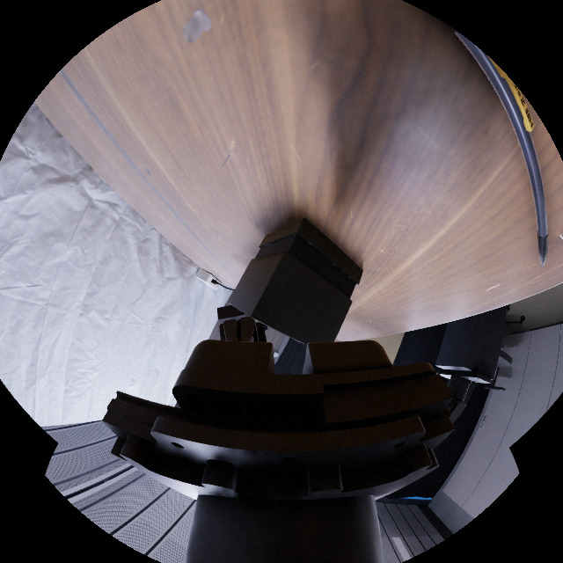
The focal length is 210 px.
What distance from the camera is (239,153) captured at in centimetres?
13.5

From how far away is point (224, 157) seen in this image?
14.6cm

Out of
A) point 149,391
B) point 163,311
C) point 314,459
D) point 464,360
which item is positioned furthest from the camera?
point 149,391

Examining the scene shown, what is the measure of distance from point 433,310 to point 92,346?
2.778 feet

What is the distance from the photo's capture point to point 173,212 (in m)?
0.342

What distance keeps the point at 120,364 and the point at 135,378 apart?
0.463ft

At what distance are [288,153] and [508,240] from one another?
14.9 cm

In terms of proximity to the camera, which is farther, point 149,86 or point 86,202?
point 86,202

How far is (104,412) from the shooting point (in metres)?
0.539

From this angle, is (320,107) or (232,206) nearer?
(320,107)

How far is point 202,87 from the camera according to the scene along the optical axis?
0.271ft

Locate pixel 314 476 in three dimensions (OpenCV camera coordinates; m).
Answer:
(0.006, 0.035, 0.026)

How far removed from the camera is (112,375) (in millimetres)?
566

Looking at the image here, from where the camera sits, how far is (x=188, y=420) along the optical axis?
0.035 meters

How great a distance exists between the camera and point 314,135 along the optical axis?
0.095 meters

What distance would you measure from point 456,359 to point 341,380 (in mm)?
594

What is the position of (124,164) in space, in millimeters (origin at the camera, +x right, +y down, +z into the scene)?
(-243, -182, 226)
